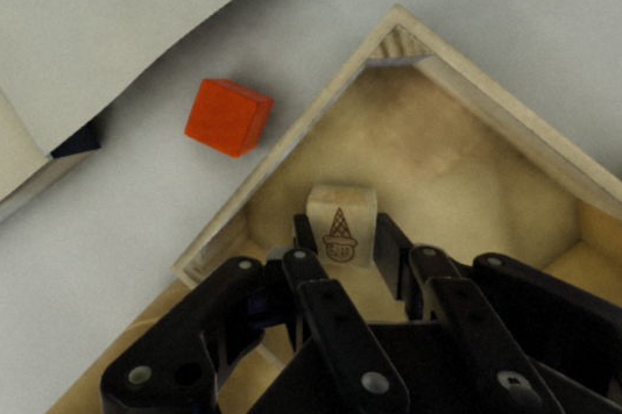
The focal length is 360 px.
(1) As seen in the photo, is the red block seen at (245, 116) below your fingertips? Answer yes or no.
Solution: No.
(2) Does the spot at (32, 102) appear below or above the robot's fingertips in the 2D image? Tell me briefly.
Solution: The spot at (32, 102) appears above the robot's fingertips in the 2D image.
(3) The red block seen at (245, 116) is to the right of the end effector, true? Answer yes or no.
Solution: no
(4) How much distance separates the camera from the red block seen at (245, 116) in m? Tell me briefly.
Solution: The camera is 0.16 m from the red block seen at (245, 116).
